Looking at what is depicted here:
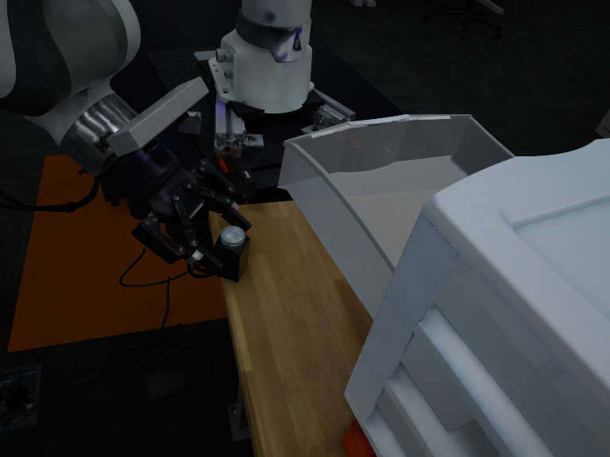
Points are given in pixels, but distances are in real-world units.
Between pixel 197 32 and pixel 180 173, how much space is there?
716mm

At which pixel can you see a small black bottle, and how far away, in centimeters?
(235, 255), 54.5 centimeters

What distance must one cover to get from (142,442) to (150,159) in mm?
871

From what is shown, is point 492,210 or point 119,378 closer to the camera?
point 492,210

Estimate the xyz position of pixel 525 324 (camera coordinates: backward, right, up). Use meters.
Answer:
(-0.217, 0.107, -0.047)

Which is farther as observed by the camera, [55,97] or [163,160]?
[163,160]

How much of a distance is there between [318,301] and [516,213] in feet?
1.147

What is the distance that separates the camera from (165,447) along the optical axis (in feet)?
3.577

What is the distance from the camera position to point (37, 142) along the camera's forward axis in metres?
1.854

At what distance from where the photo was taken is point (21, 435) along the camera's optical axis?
1.066m

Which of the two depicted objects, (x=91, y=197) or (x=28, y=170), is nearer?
(x=91, y=197)

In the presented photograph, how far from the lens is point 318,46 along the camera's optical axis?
116.9 centimetres

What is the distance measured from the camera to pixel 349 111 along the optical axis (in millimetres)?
827

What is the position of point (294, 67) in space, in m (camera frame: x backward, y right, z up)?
(-0.746, -0.018, 0.269)

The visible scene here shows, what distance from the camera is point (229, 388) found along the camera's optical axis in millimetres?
1219

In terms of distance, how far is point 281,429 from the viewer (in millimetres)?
455

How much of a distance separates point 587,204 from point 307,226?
16.95 inches

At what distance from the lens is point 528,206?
0.267m
